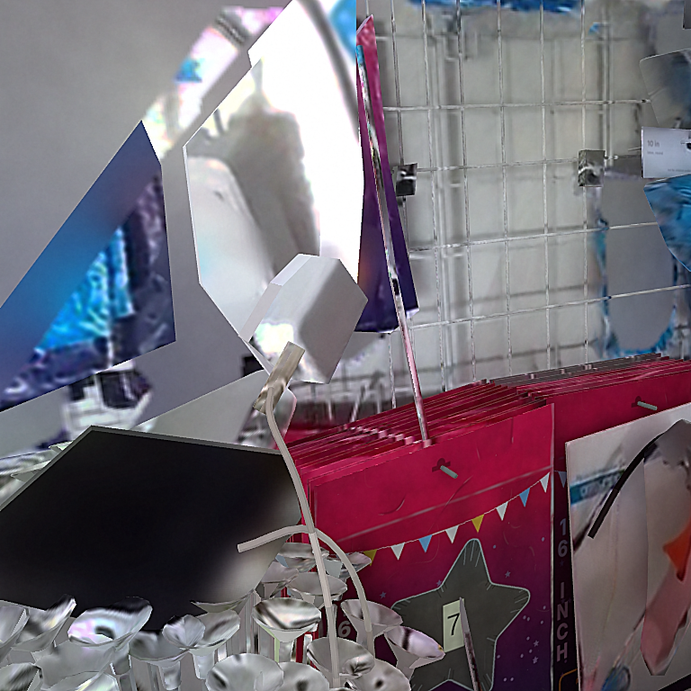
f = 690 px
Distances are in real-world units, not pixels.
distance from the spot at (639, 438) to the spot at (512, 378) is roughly 98 mm
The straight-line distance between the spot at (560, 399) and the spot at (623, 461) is 63 mm.
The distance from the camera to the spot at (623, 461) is 476 mm.
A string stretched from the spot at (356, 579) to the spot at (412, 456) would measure 94 mm.
